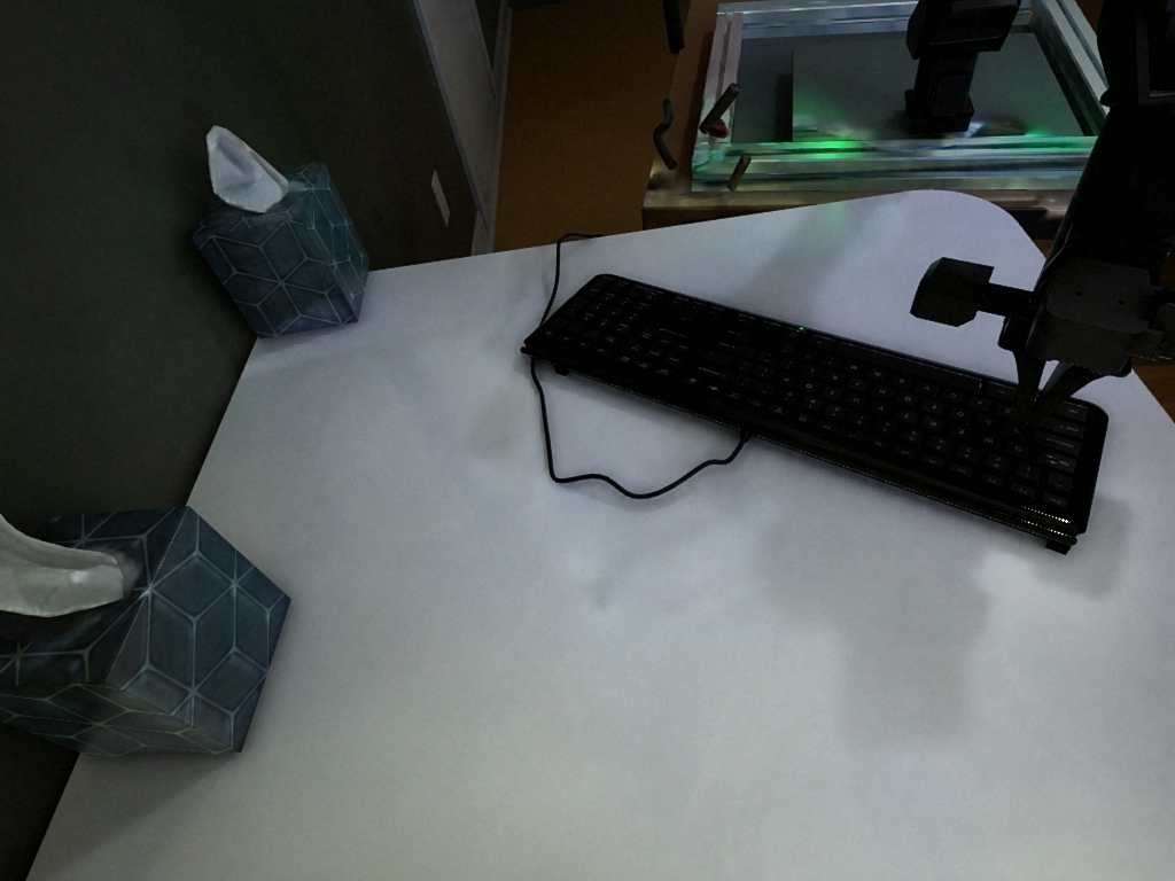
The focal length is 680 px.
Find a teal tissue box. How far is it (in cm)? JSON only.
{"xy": [286, 252], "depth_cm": 66.1}
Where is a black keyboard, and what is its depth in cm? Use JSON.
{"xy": [1025, 489], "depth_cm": 45.7}
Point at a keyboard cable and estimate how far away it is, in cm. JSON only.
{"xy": [722, 461], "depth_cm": 51.9}
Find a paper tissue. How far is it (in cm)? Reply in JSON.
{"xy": [100, 579], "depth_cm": 38.5}
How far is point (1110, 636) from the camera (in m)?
0.415
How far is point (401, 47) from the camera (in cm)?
149.6
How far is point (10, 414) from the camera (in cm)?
46.0
